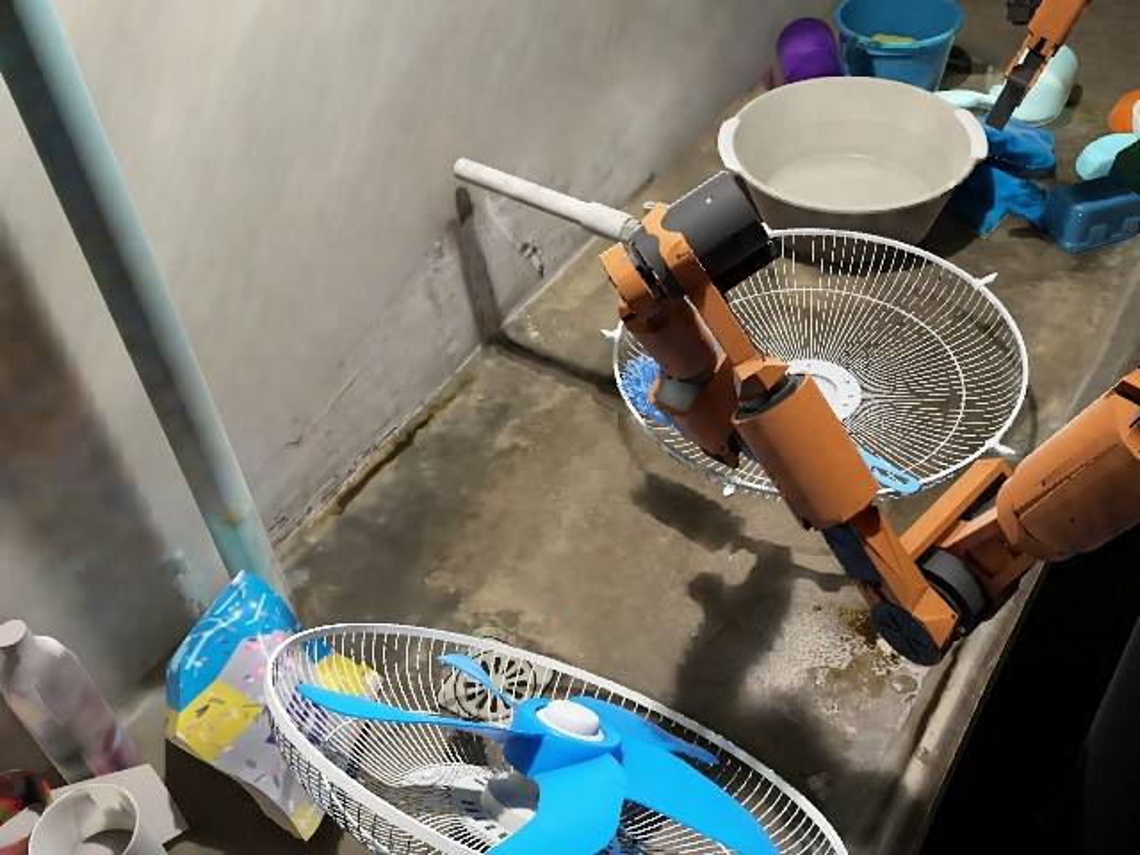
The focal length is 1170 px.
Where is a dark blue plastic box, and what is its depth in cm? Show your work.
Location: (1071, 214)
Endpoints: (1084, 182), (1100, 247)
Size in pixels = √((1100 - 1084)² + (247 - 182)²) = 67 px
Actual size ≈ 8.3 cm
Distance = focal length × actual size / size in pixels = 1170 × 8.3 / 67 = 144.9 cm
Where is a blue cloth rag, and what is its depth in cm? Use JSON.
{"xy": [971, 202], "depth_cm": 148.7}
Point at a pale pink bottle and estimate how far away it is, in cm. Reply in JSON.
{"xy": [50, 709], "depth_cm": 91.7}
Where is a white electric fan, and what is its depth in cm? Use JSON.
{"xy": [554, 759], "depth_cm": 78.3}
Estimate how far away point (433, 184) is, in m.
1.19
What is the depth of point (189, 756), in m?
1.03
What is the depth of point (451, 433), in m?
1.29
